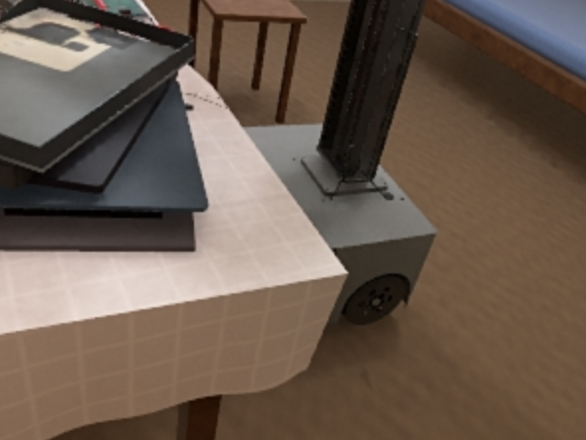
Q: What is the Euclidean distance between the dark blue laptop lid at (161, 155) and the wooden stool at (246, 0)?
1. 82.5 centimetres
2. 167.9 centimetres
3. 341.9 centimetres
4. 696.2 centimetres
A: 2. 167.9 centimetres
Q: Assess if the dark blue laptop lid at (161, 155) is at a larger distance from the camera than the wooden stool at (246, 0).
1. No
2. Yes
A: 1. No
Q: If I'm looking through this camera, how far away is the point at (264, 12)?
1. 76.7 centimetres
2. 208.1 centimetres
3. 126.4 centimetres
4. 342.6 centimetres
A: 2. 208.1 centimetres
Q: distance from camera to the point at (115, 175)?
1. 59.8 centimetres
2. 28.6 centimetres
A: 1. 59.8 centimetres
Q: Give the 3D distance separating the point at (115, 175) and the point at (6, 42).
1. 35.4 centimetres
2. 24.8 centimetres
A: 2. 24.8 centimetres
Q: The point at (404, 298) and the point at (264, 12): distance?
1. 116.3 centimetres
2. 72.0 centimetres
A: 1. 116.3 centimetres
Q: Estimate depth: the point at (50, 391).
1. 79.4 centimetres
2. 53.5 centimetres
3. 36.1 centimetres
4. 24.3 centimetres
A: 2. 53.5 centimetres
